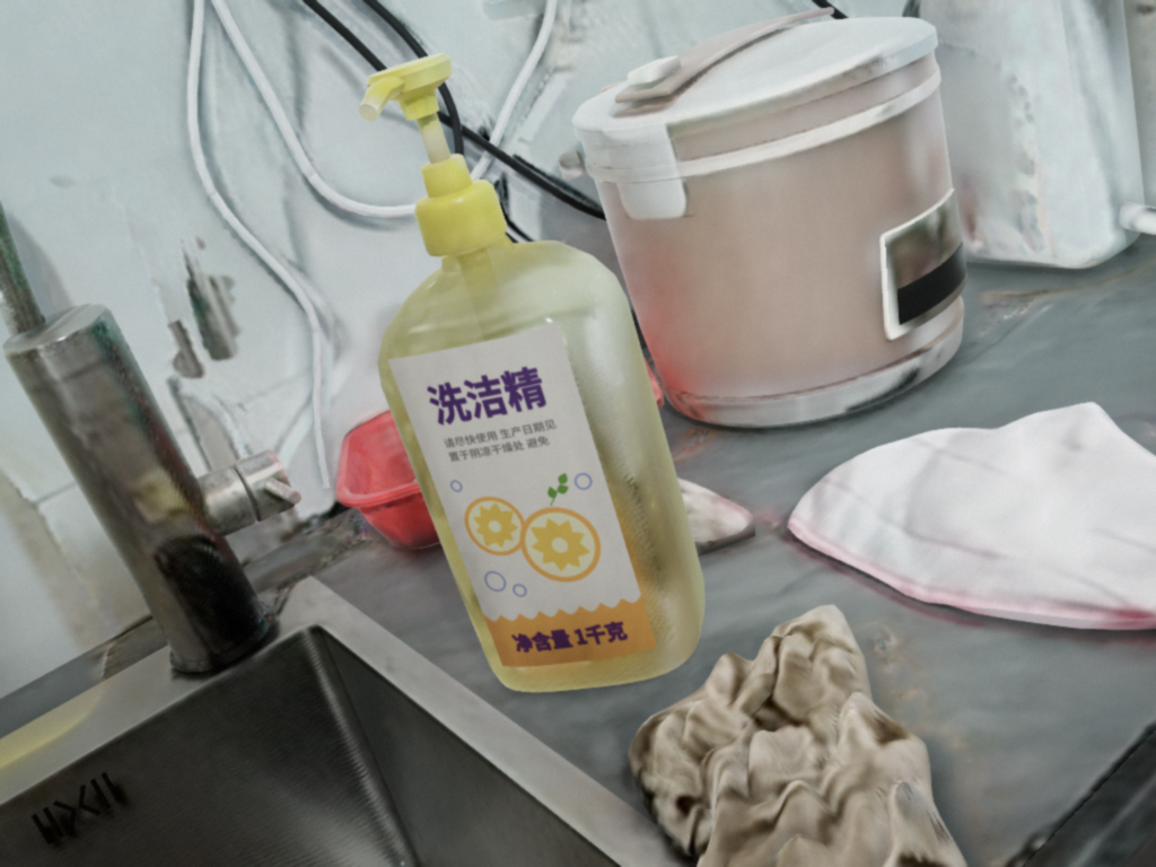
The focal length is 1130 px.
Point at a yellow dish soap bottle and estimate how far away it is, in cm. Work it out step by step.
Position in the image: (518, 509)
Edge pixels: (477, 247), (600, 686)
Span in pixels = √((600 − 477)² + (686 − 247)²) = 456 px
Physical span ≈ 20.7 cm
Depth = focal length × physical span / span in pixels = 1130 × 20.7 / 456 = 51.3 cm
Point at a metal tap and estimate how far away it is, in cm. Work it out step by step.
Position in the image: (209, 619)
Edge pixels: (48, 316), (236, 662)
Span in pixels = √((236 − 48)² + (662 − 316)²) = 394 px
Physical span ≈ 21.8 cm
Depth = focal length × physical span / span in pixels = 1130 × 21.8 / 394 = 62.5 cm
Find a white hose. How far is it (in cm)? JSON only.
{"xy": [290, 137], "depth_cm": 71.8}
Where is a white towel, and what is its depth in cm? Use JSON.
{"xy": [978, 506], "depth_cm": 54.9}
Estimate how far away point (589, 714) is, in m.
0.519
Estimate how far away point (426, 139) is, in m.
0.469
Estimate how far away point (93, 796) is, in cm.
61.3
